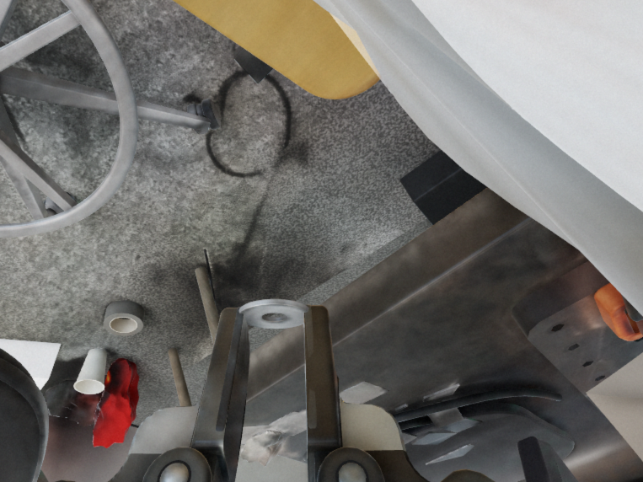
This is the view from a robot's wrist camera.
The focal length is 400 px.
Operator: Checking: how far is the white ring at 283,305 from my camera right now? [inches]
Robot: Maybe 4.0 in.
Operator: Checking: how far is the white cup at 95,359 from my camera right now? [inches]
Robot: Maybe 51.1 in.
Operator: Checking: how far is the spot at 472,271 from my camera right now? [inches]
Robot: Maybe 6.4 in.
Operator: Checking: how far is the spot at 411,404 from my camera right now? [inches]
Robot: Maybe 9.3 in.
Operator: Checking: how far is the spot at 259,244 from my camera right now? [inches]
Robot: Maybe 45.4 in.
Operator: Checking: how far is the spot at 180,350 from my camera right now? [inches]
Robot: Maybe 56.3 in.
